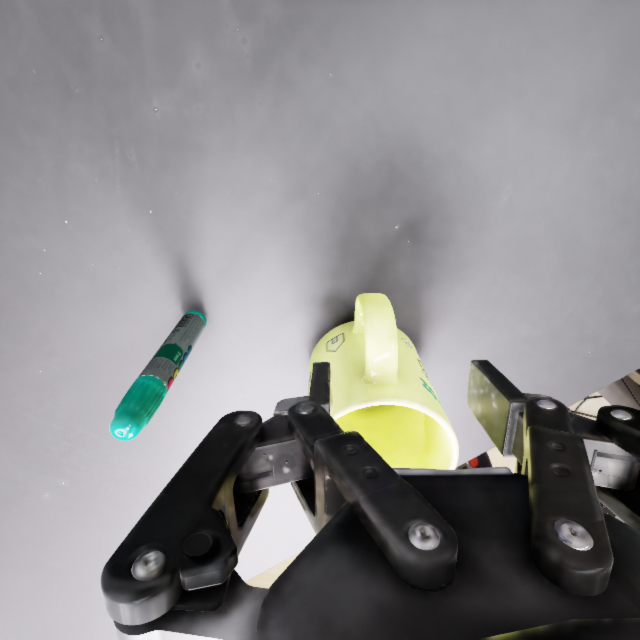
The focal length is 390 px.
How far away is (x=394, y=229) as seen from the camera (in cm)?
25.3

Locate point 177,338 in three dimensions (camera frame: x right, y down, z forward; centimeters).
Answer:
(-8.8, 1.1, 23.9)

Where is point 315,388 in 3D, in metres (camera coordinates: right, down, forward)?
(-0.002, 0.024, 0.138)

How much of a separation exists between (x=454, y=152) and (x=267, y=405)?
229 mm

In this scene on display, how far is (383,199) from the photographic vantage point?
0.245m

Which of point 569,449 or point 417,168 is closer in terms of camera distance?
point 569,449

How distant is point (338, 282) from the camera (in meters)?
0.270

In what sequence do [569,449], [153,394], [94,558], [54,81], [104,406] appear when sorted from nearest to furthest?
1. [569,449]
2. [153,394]
3. [54,81]
4. [104,406]
5. [94,558]

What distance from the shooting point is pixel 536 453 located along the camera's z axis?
0.089 meters

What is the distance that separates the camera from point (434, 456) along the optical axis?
0.778 feet

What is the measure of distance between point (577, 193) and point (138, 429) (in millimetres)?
286

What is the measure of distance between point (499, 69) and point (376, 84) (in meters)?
0.068

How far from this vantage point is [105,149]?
23.2 centimetres

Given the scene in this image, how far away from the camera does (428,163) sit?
0.235m

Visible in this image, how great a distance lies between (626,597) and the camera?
0.205 feet

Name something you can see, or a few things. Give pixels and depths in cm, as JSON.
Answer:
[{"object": "marker", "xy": [180, 345], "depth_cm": 23.5}]

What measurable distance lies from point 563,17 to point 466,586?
0.268m

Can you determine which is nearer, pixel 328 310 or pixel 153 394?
pixel 153 394
